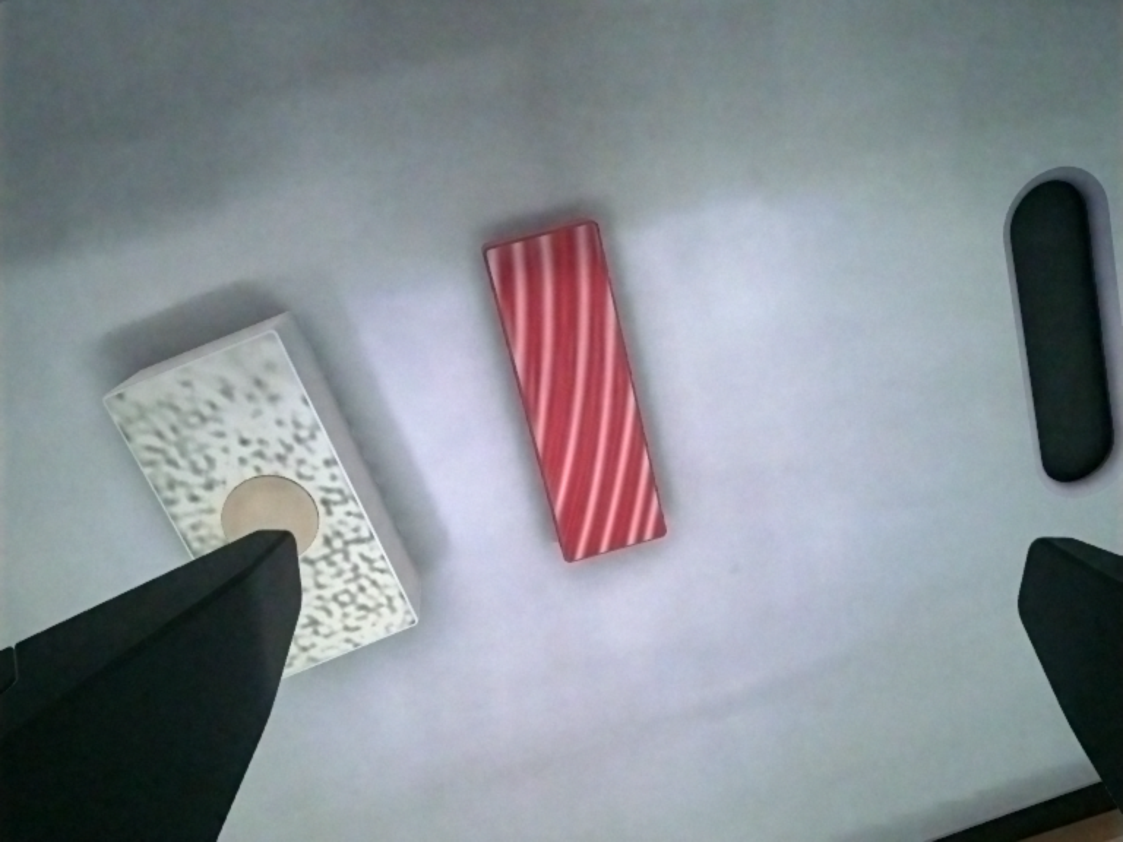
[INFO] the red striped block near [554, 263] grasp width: 2.5 centimetres
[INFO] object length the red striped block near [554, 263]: 7.5 centimetres
